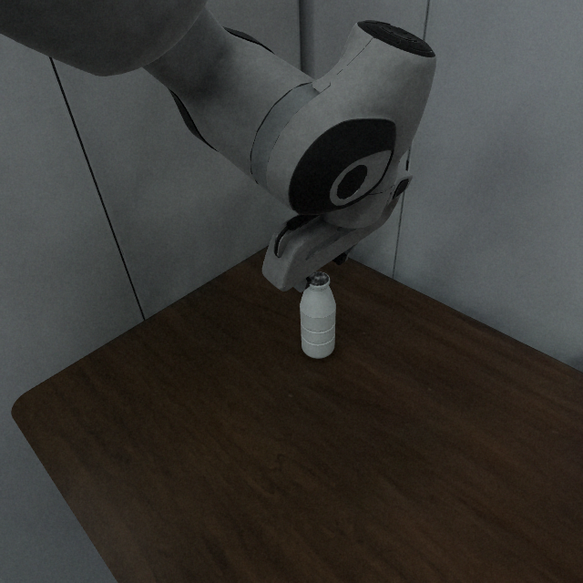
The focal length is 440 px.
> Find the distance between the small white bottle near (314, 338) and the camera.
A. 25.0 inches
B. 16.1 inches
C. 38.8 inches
A
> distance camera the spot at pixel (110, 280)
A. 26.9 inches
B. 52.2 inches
A
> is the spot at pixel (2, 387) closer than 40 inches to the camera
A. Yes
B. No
A
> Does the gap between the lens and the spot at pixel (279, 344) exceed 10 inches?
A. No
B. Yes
B
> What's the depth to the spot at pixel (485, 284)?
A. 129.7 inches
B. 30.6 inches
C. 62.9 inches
B
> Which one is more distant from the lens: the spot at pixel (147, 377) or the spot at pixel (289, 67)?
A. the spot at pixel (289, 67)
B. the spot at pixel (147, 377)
B
